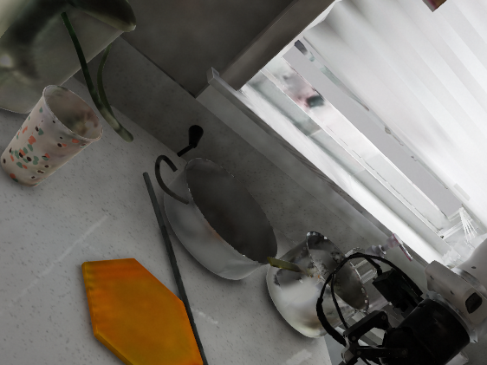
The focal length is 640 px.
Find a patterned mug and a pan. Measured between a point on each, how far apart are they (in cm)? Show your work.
Patterned mug: pixel (22, 161), depth ≈ 78.8 cm
Pan: pixel (237, 224), depth ≈ 119.1 cm
Offset in the image plane ≈ 28.9 cm
Depth offset = 119.1 - 78.8 = 40.3 cm
Distance = √(offset in the image plane² + depth offset²) = √(28.9² + 40.3²) = 49.6 cm
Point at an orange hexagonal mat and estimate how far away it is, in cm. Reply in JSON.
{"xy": [152, 348], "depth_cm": 79.0}
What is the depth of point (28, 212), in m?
0.788
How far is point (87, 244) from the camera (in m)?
0.837
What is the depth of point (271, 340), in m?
1.044
